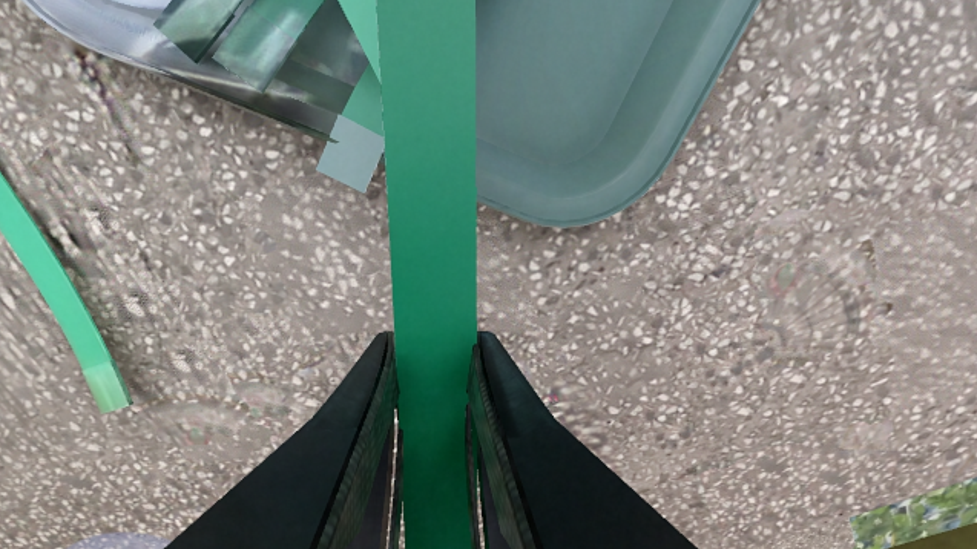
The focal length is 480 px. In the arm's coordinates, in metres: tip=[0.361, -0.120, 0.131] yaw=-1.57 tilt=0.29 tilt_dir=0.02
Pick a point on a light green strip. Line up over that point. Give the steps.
Light green strip: at (34, 252)
Going straight down, the gripper lands at: (434, 248)
Offset right in the image ≈ -0.147 m
Offset up in the image ≈ 0.001 m
Image right, in the arm's axes = (cos(yaw), sin(yaw)) = (cos(-1.57), sin(-1.57)) = (0.001, -1.000)
Image up, in the arm's axes = (-sin(yaw), cos(yaw)) = (1.000, 0.001)
Move = offset right × image right + offset up × image up = -0.147 × (0.001, -1.000) + 0.001 × (1.000, 0.001) = (0.001, 0.147) m
Target = tip + move = (0.361, -0.120) + (0.001, 0.147) = (0.362, 0.027) m
Distance to move = √(0.001² + 0.147²) = 0.147 m
Already lined up (within 0.02 m)? 0.147 ≥ 0.02, so no
